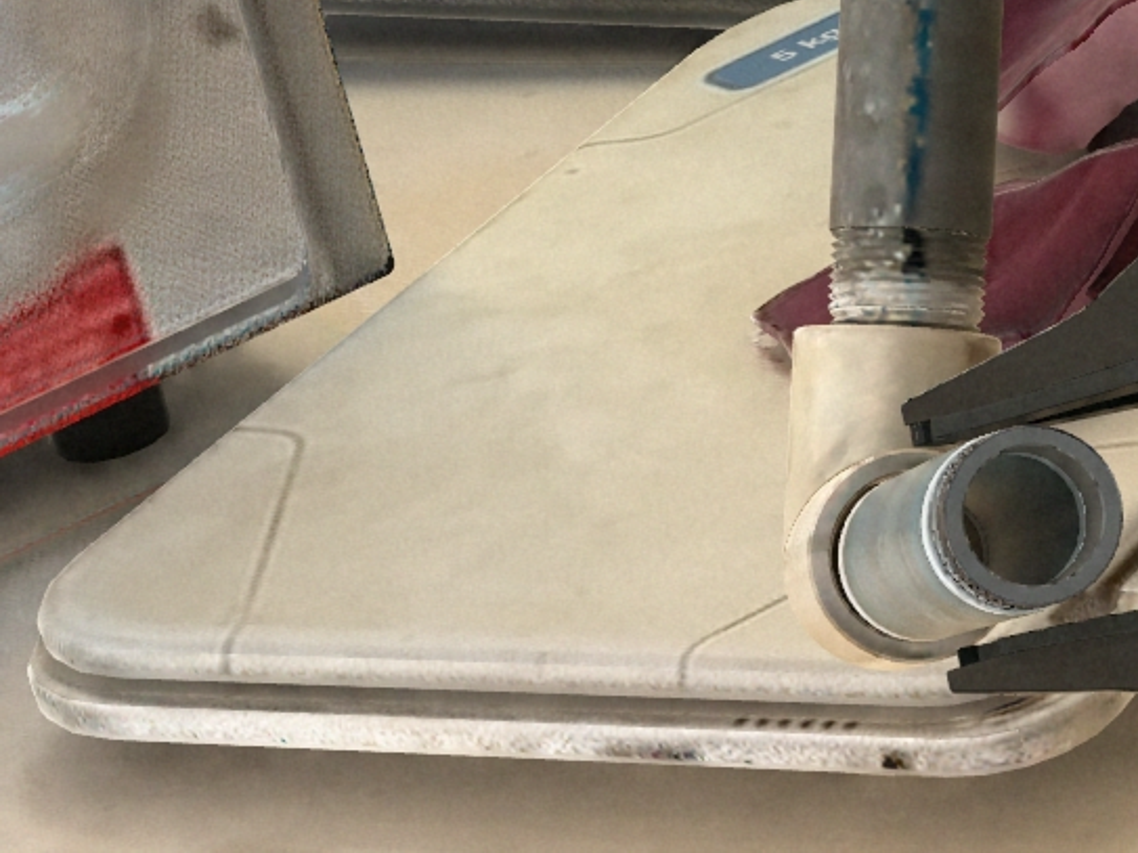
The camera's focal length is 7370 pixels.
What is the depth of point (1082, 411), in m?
0.903
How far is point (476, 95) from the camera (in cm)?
149.3
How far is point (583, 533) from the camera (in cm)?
120.2
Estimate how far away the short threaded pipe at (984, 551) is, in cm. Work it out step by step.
Actual span ~ 2.1 cm
Edges: (941, 455), (1014, 617)
Span in pixels = sqrt((1014 - 941)**2 + (617 - 455)**2) = 178 px
Depth = focal length * actual span / span in pixels = 7370 * 2.1 / 178 = 86.9 cm
